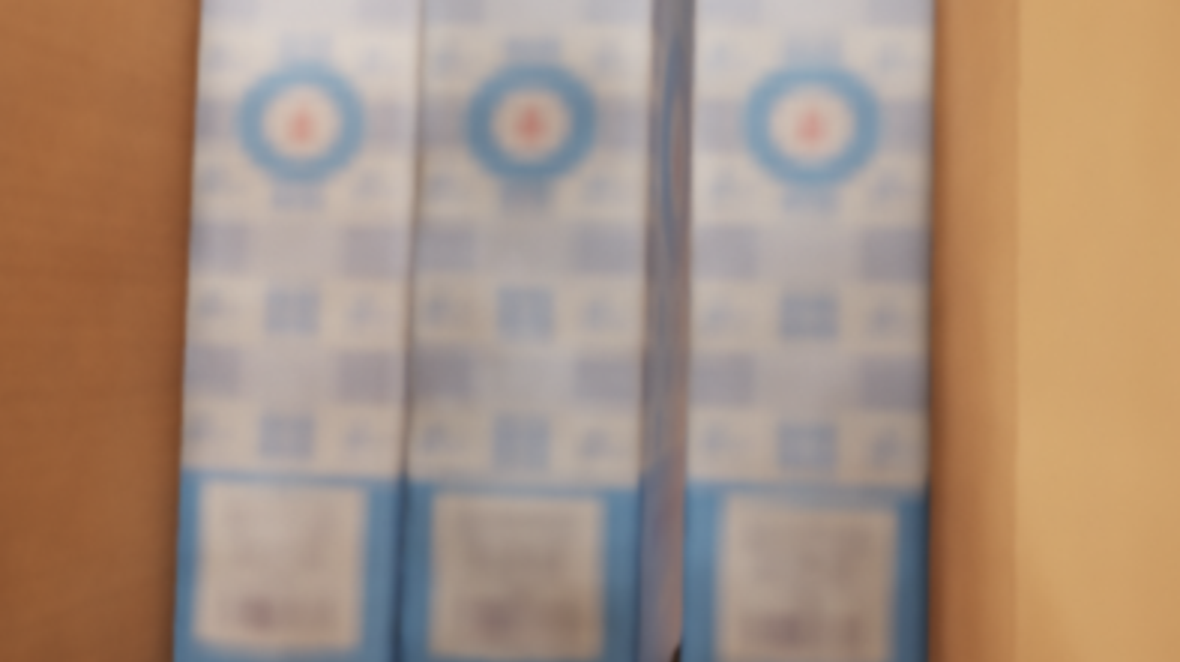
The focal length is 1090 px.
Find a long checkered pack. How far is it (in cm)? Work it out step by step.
Location: (792, 522)
Opposite edges: (688, 289), (933, 289)
Size in the image = 933 - 688 = 245 px
Physical size ≈ 8.7 cm
Depth = focal length × physical size / size in the image = 1090 × 8.7 / 245 = 38.7 cm
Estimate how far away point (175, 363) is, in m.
0.400
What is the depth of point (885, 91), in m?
0.391
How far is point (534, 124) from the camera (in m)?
0.399
